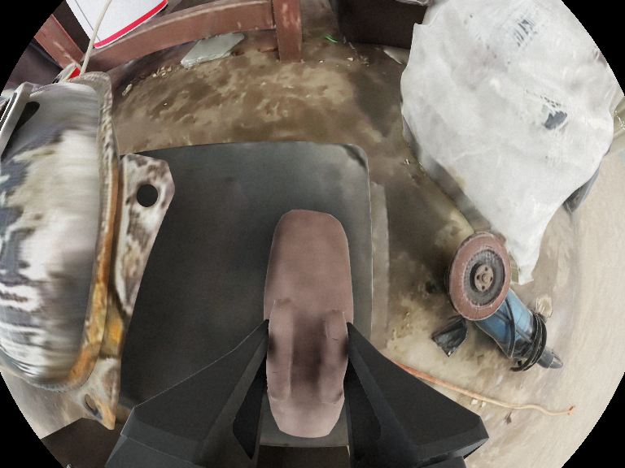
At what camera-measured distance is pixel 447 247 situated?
34.0 cm

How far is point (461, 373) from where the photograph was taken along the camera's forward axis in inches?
11.88

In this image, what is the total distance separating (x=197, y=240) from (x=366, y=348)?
0.405 ft

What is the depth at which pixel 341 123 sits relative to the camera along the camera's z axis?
372mm

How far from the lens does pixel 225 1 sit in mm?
250

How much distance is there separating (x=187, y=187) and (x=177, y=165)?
23mm

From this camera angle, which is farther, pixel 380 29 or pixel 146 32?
pixel 380 29

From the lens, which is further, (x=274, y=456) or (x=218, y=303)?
(x=274, y=456)

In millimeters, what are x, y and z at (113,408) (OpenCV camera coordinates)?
(-107, 94, 68)

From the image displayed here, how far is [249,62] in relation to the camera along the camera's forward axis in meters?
0.397

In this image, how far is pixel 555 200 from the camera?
7.03 inches

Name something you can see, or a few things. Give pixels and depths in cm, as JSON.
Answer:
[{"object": "extension cord", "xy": [408, 369], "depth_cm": 29.6}, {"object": "blue angle grinder", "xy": [478, 302], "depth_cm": 22.6}]

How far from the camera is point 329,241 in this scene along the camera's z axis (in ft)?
0.369

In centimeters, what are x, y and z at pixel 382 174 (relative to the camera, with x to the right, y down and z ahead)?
(11.1, -9.6, 35.8)

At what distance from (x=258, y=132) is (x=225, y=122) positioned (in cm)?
6.9

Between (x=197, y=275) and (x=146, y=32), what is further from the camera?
(x=146, y=32)

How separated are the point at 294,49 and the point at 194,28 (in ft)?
0.672

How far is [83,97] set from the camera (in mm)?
85
